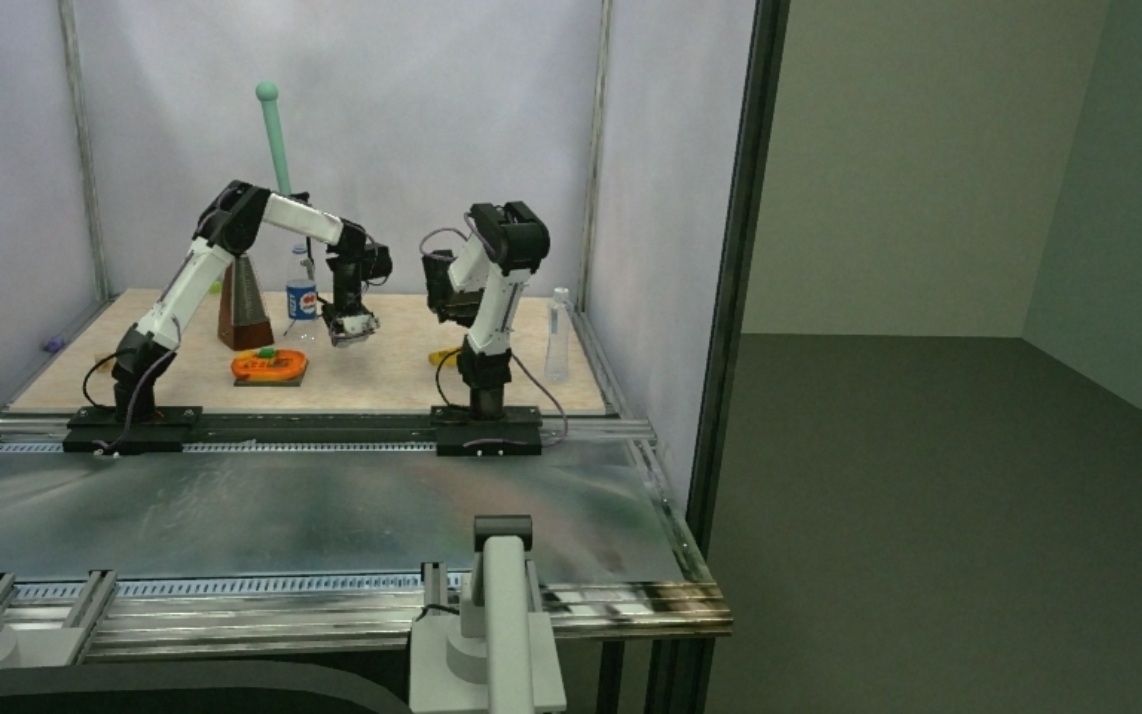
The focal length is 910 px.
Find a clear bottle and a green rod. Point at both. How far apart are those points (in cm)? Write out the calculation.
Clear bottle: at (302, 301), depth ≈ 196.4 cm
Green rod: at (265, 97), depth ≈ 196.0 cm
Difference in the image plane ≈ 44.7 cm
Depth difference = 196.4 - 196.0 = 0.4 cm
Distance = sqrt(difference in the image plane^2 + depth difference^2) = sqrt(44.7^2 + 0.4^2) = 44.7 cm
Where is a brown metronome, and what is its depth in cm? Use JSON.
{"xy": [263, 333], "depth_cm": 198.6}
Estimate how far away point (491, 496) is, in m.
1.475
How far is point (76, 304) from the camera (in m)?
2.127
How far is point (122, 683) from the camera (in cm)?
55.1
